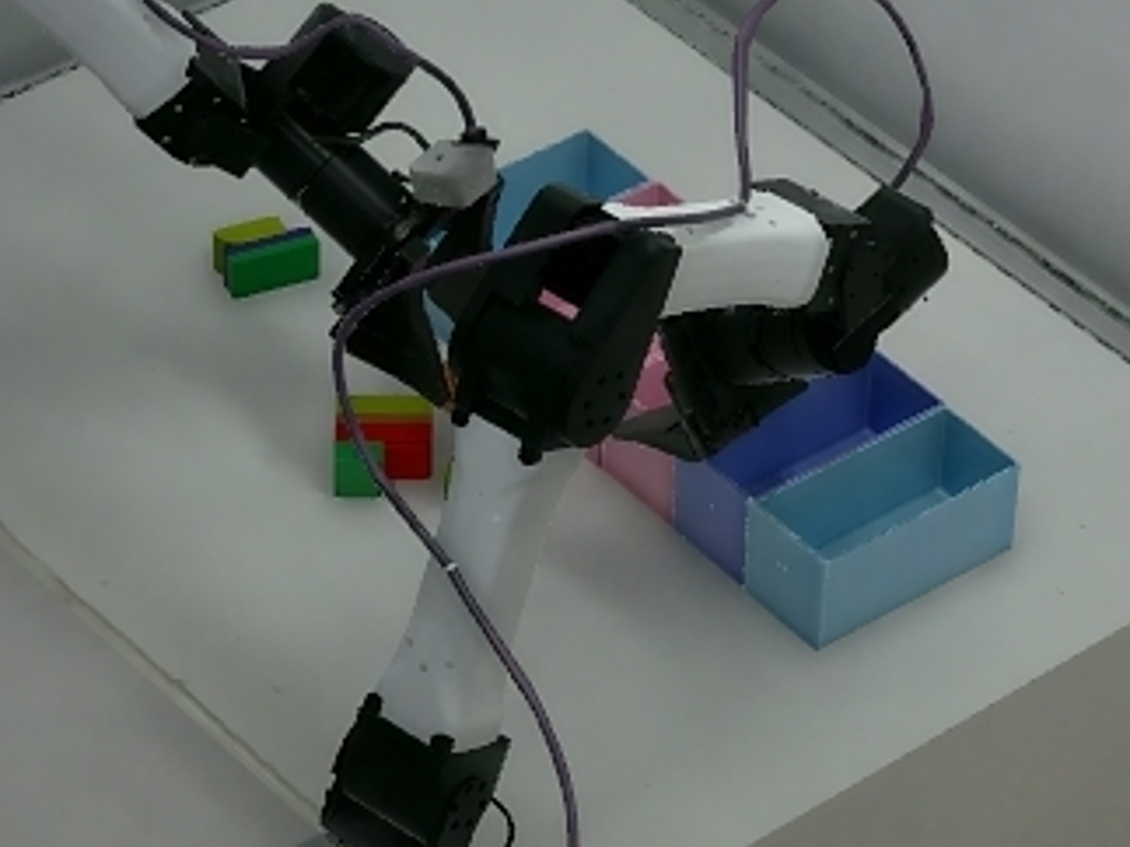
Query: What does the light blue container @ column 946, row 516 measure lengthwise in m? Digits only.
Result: 0.19
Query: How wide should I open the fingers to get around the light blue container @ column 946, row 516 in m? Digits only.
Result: 0.10
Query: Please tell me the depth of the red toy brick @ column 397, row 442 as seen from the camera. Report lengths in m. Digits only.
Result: 3.69
